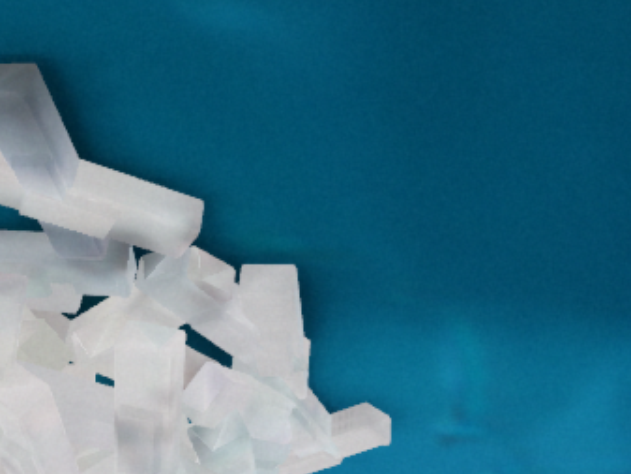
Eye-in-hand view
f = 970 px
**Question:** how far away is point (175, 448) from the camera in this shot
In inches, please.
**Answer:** ~5.0 inches

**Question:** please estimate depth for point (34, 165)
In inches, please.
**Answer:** ~4.1 inches

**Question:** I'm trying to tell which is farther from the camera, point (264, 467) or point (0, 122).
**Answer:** Point (264, 467)

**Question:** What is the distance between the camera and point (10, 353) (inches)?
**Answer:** ~4.4 inches

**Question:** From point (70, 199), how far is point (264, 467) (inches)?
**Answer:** ~2.8 inches

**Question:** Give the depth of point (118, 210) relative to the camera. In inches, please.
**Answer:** ~4.4 inches

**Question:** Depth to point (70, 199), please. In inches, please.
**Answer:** ~4.4 inches

